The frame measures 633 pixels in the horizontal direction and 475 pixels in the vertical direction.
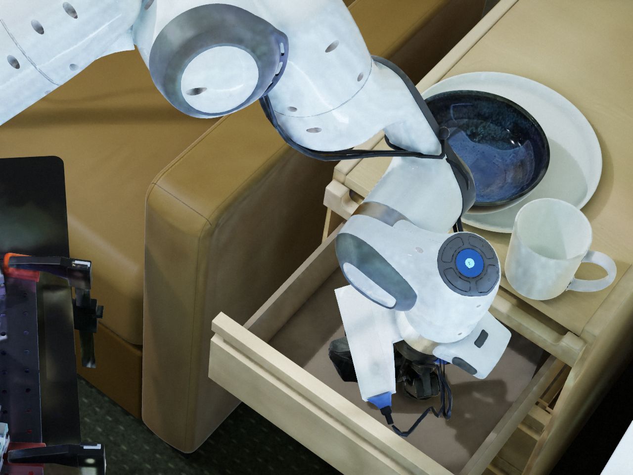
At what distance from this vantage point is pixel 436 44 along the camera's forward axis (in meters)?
2.150

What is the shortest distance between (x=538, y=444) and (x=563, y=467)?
0.520 m

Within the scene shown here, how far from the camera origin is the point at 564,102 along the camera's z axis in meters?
1.896

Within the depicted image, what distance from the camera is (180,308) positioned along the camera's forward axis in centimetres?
195.1

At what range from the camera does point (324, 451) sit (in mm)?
1774

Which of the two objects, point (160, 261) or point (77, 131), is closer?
point (160, 261)

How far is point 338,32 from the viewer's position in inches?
50.38

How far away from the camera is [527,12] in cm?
201.6

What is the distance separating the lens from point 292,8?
1.259 meters

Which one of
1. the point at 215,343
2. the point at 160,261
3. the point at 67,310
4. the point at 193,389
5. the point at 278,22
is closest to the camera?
the point at 278,22

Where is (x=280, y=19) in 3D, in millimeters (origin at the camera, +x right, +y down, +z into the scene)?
(-32, -193, 1253)

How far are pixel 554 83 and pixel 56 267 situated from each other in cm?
73.9

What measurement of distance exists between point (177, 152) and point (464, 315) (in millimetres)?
786

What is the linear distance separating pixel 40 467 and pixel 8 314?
20.0 cm

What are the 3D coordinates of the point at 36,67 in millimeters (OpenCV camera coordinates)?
(-233, -142, 1183)

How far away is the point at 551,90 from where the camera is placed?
6.244ft

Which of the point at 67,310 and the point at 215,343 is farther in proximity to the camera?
the point at 215,343
